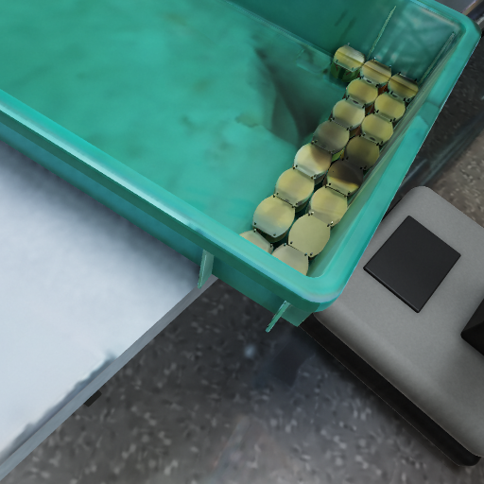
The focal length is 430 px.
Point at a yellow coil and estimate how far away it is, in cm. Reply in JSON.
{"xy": [321, 158], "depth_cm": 33.0}
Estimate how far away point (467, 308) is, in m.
0.931
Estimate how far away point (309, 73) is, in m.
0.394
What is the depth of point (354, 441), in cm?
96.9
